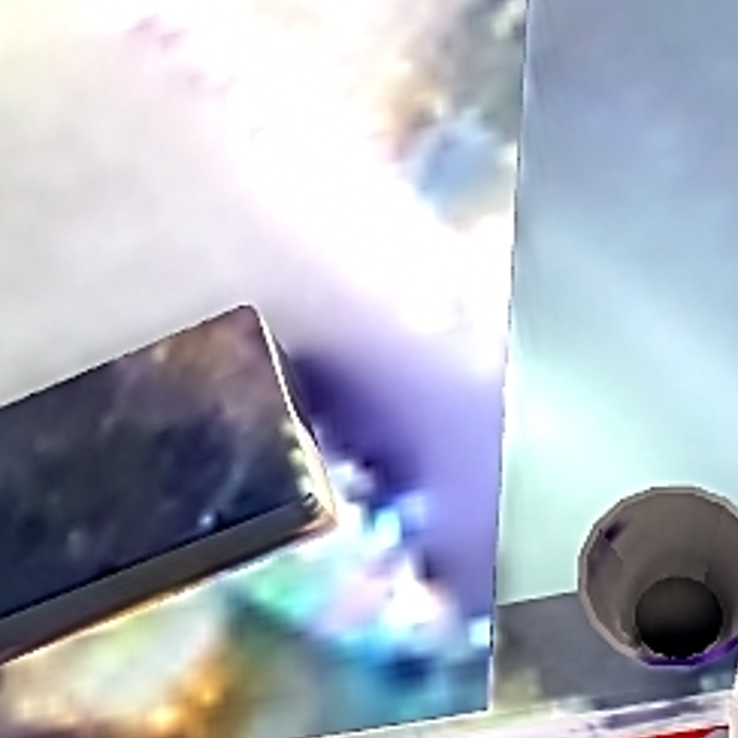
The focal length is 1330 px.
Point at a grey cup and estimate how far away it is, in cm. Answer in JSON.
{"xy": [703, 545], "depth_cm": 35.7}
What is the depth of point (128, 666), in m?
0.41
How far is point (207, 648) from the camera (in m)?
0.40
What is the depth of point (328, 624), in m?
0.40
